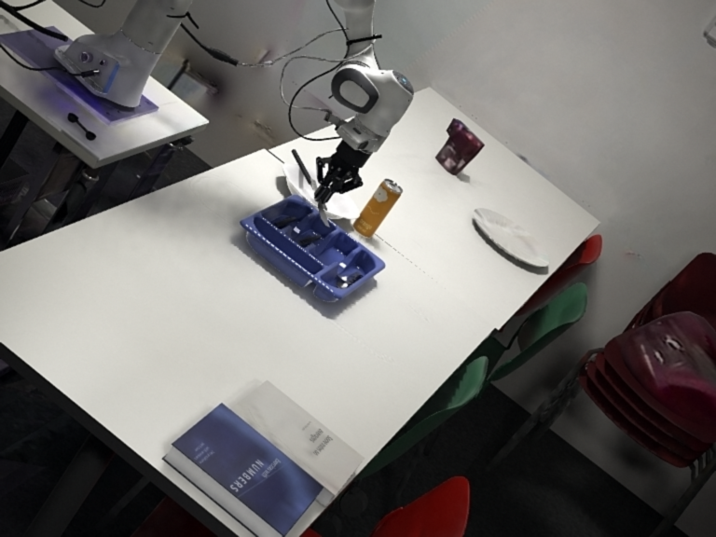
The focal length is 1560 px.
1. What is the distance between the camera and the white book at (255, 411) (feet)?
approx. 9.2 feet
2. How far away does the white plate at (533, 254) sit from the point where this was shot (feet)?
approx. 14.7 feet
3. The blue cutlery tray at (340, 262) vs the blue book at (250, 488): is the first one nearer the camera? Return a boolean.
false
4. Find the distance between the spot at pixel (67, 366) and the camera. [feet]
approx. 8.6 feet
5. is the spot at pixel (558, 213) nearer to camera compared to the spot at pixel (76, 258)
Return a boolean.
false
6. Where along the depth axis is the spot at pixel (228, 355), counting from the camera (feet)?
approx. 9.8 feet
7. between the spot at pixel (46, 254) and the spot at pixel (559, 281) which is further from camera
the spot at pixel (559, 281)
